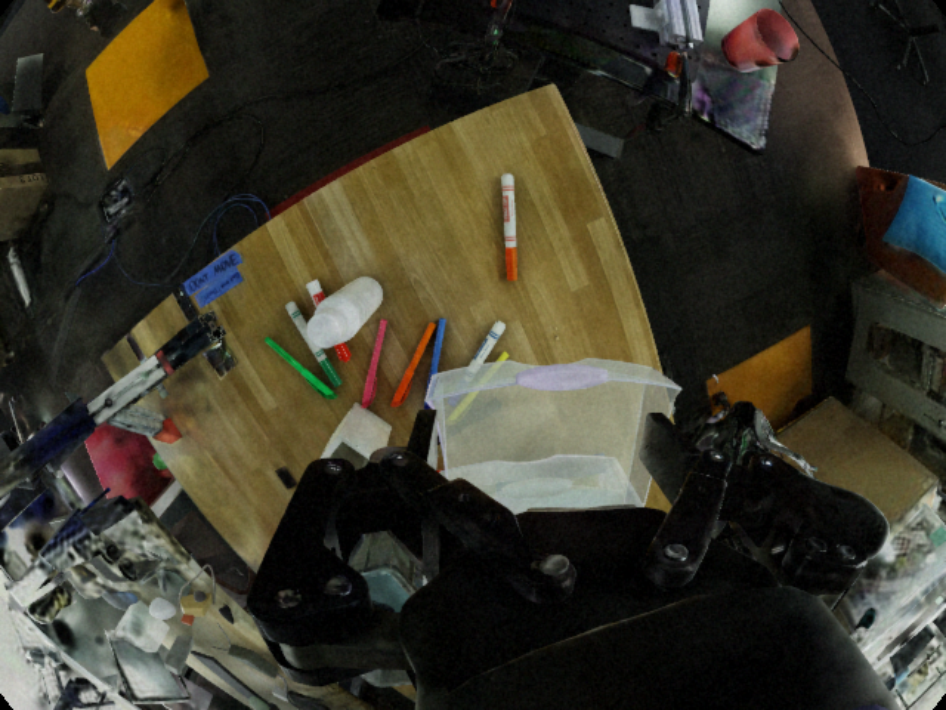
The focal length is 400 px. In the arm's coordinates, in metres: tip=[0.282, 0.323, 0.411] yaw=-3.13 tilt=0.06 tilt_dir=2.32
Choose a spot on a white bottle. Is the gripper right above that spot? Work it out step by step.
White bottle: pixel (362, 299)
Going straight down, the gripper lands at: (486, 282)
Gap right in the picture ≈ -0.140 m
Gap up in the picture ≈ -0.003 m
Picture right, in the arm's axes = (cos(yaw), sin(yaw)) = (cos(-3.13), sin(-3.13)) = (-1.000, -0.012)
Picture up, in the arm's axes = (-sin(yaw), cos(yaw)) = (0.012, -1.000)
Move = gap right × picture right + gap up × picture up = -0.140 × (-1.000, -0.012) + (-0.003) × (0.012, -1.000) = (0.140, 0.005) m
Target = tip + move = (0.282, 0.323) + (0.140, 0.005) = (0.422, 0.328) m
Distance to move = √(0.140² + 0.005²) = 0.140 m
Lined up (within 0.02 m)? 0.140 ≥ 0.02, so no
